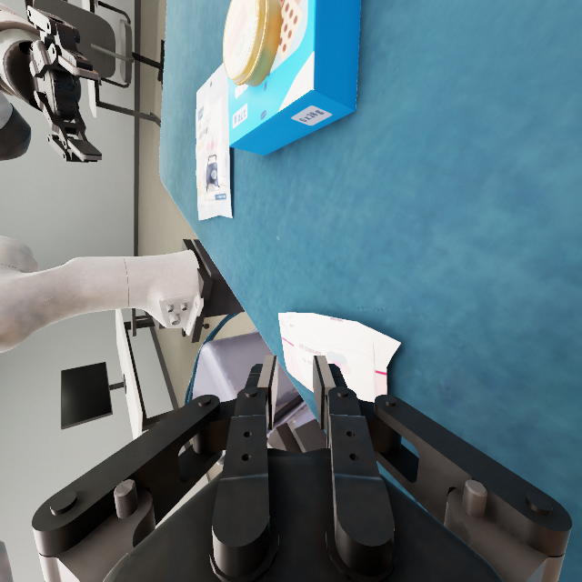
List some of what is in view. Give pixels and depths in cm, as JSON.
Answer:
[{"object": "blue cookie box", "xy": [329, 74], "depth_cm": 22.7}, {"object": "small round tin", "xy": [258, 79], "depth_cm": 27.0}]

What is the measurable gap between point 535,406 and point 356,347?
124 mm

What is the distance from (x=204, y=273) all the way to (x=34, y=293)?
279 millimetres

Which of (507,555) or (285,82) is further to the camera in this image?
(285,82)

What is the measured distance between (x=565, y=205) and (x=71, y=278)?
635 millimetres

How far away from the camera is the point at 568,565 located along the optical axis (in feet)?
0.526

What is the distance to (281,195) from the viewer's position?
0.357 metres

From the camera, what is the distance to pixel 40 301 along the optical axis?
0.439 m

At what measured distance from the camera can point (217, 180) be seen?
0.482m

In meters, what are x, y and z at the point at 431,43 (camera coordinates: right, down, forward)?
(0.103, -0.181, 0.196)

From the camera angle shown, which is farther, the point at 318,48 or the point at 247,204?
the point at 247,204

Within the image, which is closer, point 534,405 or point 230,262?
point 534,405

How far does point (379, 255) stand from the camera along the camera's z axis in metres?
0.246

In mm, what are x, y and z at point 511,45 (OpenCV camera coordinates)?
(133, -147, 161)

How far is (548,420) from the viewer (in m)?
0.162

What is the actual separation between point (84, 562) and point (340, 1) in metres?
0.357

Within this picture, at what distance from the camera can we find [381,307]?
0.249m

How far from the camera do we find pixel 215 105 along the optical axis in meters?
0.475
